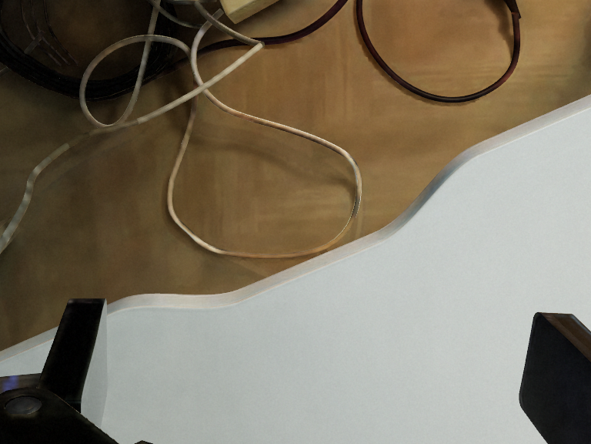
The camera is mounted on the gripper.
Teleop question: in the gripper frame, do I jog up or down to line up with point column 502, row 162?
Move the gripper down.
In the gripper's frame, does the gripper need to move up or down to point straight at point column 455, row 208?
Shift down.
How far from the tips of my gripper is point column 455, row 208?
That's about 372 millimeters.
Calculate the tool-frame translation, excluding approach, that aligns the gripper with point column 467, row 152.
Move the gripper 156 millimeters to the right and 45 millimeters down.
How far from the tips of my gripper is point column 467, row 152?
That's about 380 millimeters.
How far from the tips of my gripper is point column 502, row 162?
That's about 374 millimeters.
